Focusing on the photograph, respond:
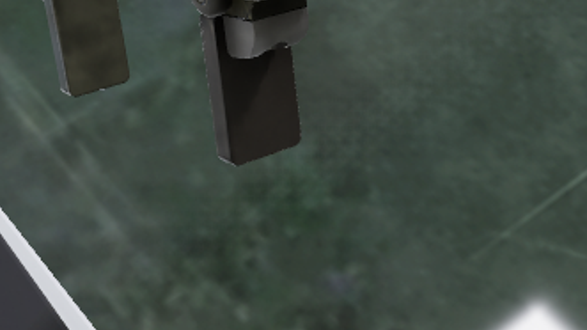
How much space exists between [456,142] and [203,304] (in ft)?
1.110

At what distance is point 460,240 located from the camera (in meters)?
1.189

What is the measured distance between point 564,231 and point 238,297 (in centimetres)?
34.8

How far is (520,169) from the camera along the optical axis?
1.247 m

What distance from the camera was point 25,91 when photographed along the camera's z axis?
1221 mm

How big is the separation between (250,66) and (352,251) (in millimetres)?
898

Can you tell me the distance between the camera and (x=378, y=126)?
1.255 m

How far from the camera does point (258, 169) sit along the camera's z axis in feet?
3.952

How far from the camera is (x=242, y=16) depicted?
26.2cm

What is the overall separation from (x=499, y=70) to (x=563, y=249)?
0.231m

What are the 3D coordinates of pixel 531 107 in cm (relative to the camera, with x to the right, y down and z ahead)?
(26.1, -6.4, 129.6)

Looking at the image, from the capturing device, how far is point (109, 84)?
35.9 centimetres

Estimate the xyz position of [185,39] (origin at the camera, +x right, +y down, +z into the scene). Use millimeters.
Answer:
(-122, -141, 1288)

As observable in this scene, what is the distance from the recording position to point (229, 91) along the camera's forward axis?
27.5 centimetres

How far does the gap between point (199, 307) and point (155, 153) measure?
18.3 cm

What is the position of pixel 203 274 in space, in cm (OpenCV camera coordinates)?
(-8.9, 10.7, 112.9)

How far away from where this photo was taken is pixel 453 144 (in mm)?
1254

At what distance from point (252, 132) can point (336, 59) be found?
3.362 feet
